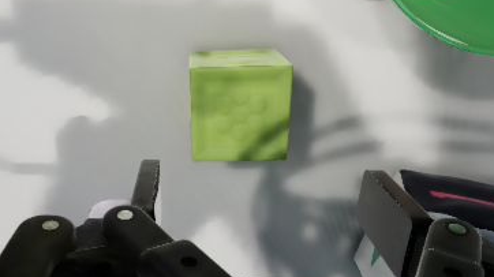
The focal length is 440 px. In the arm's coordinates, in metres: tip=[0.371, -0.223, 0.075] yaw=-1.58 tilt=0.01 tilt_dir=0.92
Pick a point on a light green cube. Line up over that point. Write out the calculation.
Light green cube: at (250, 104)
Spot straight below the gripper: (237, 118)
Offset right in the picture ≈ 0.007 m
Offset up in the picture ≈ 0.008 m
Picture right, in the arm's axes = (cos(yaw), sin(yaw)) = (cos(-1.58), sin(-1.58)) = (-0.009, -1.000)
Picture up, in the arm's axes = (-sin(yaw), cos(yaw)) = (1.000, -0.009)
Move = offset right · picture right + offset up · picture up = 0.007 · (-0.009, -1.000) + 0.008 · (1.000, -0.009) = (0.008, -0.007) m
Goal = tip + move = (0.371, -0.223) + (0.008, -0.007) = (0.379, -0.230) m
Distance to move = √(0.008² + (-0.007)²) = 0.011 m
Lined up before moving (within 0.02 m)? 0.011 < 0.02, so yes
